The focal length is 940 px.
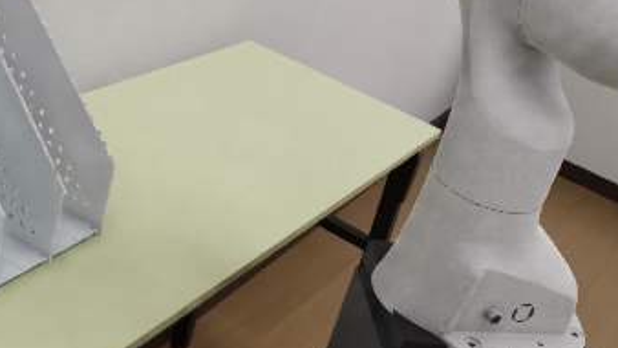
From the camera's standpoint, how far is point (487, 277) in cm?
87.1

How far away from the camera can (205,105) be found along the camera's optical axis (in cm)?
141.4

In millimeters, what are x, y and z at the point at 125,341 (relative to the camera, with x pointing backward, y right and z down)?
(-887, -176, 160)

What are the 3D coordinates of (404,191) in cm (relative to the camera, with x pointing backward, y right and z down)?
(-161.5, 16.4, 3.1)

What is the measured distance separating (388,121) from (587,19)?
2.713 ft

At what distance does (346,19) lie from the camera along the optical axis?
2.155m

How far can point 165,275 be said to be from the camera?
100.1 centimetres

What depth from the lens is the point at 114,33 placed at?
1367 mm

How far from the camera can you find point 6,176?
95.4 cm

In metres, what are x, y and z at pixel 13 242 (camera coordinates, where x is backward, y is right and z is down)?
(-0.964, -0.306, 0.071)

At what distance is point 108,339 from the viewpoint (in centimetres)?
88.3

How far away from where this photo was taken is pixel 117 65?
1.411 metres

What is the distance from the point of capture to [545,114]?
32.64 inches
